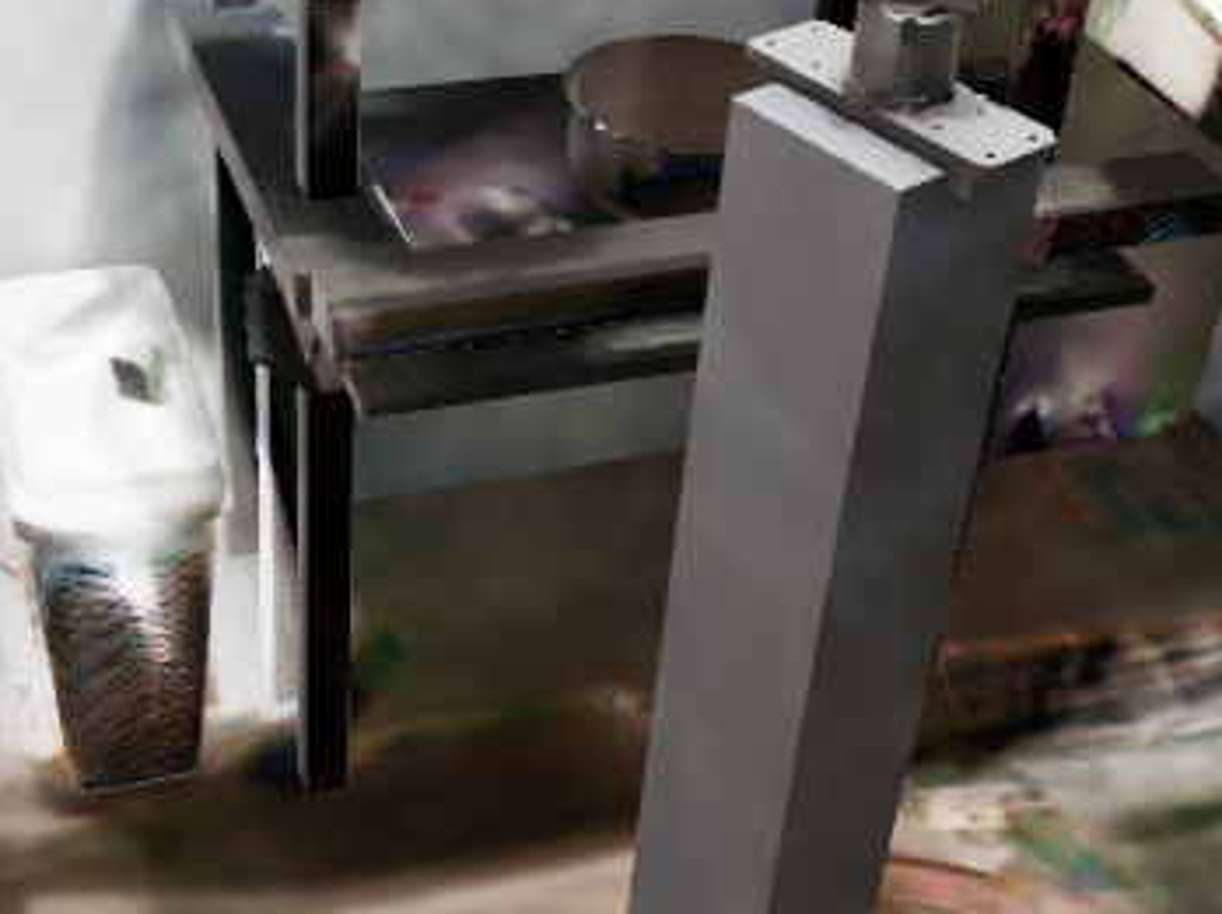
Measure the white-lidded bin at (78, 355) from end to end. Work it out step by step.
Real span: about 47.0 cm
Edge pixels: (80, 270), (167, 777)
Span in the image = sqrt((167 - 80)^2 + (777 - 270)^2) = 514 px
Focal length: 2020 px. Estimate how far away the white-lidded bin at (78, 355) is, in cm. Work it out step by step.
Depth = focal length * real span / span in the image = 2020 * 47.0 / 514 = 184.7 cm
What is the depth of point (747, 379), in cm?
132.4
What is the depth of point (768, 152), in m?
1.240
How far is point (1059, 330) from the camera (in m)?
2.284
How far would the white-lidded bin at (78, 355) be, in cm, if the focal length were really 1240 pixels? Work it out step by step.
Depth = focal length * real span / span in the image = 1240 * 47.0 / 514 = 113.4 cm
